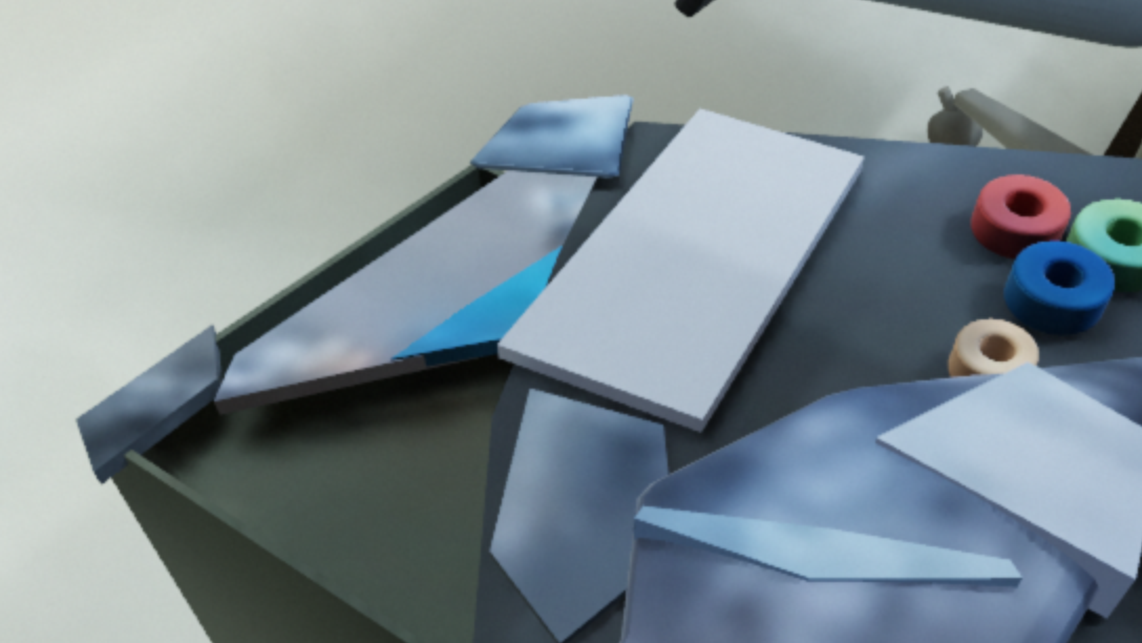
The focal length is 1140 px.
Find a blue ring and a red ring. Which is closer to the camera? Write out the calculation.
Blue ring: at (1065, 301), depth ~ 41.5 cm
Red ring: at (1029, 204), depth ~ 45.8 cm
Compare the depths: 41.5 < 45.8
Answer: blue ring
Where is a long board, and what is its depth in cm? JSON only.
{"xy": [725, 238], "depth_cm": 45.8}
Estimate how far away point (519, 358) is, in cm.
43.0
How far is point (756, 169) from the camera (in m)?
0.482
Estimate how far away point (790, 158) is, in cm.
48.5
